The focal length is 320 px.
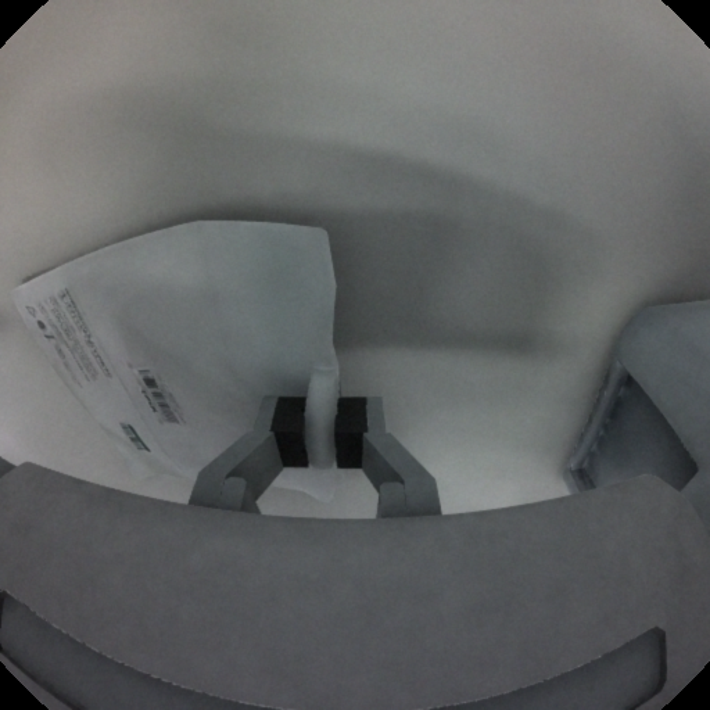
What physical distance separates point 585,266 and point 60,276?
0.237 m

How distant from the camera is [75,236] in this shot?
9.9 centimetres

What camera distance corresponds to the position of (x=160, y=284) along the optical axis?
0.100 m

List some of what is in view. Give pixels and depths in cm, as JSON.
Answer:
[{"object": "white plastic bag", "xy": [161, 319], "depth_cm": 10.6}]

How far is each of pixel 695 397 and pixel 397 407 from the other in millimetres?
140

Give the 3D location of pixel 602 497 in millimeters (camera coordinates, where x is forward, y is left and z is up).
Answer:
(55, -58, -33)

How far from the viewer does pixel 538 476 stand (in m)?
0.201

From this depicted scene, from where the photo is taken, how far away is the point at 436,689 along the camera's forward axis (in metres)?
0.029

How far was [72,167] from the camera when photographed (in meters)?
0.081

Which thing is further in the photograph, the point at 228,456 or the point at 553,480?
the point at 553,480

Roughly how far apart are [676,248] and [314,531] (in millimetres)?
199

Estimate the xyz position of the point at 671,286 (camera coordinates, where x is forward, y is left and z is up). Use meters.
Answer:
(0.112, -0.172, 0.037)

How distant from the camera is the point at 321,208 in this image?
0.102 metres

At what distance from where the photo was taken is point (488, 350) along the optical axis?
136 millimetres

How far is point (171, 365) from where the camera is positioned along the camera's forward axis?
0.114 metres

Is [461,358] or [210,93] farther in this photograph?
[461,358]

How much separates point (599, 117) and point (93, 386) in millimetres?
282

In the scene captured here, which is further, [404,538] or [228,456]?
[228,456]
